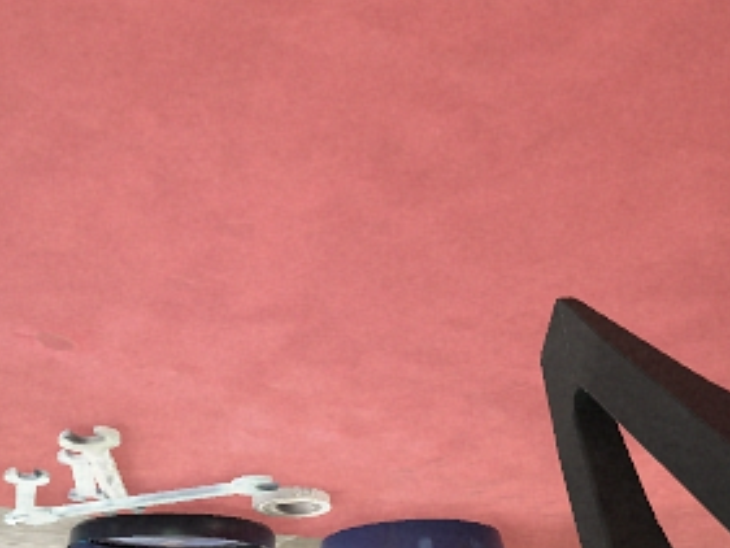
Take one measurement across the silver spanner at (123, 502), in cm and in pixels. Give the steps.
Physical size ≈ 14.8 cm
Opposite edges: (13, 517), (277, 482)
Size in the image = √((277 - 13)² + (517 - 482)²) = 266 px
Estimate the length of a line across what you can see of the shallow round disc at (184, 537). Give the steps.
Physical size ≈ 12.4 cm
Opposite edges: (68, 537), (275, 537)
Size in the image = 275 - 68 = 207 px
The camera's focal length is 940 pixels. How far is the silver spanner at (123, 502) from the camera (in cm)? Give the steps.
Depth = focal length · physical size / size in the image = 940 · 14.8 / 266 = 52.3 cm
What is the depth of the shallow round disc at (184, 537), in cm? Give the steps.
Depth = focal length · physical size / size in the image = 940 · 12.4 / 207 = 56.3 cm
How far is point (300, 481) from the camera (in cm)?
51.3
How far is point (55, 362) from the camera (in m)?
0.37
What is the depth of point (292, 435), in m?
0.45
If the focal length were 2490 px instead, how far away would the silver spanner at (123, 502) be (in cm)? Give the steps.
Depth = focal length · physical size / size in the image = 2490 · 14.8 / 266 = 138.5 cm
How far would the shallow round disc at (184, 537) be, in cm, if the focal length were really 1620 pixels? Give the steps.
Depth = focal length · physical size / size in the image = 1620 · 12.4 / 207 = 97.0 cm
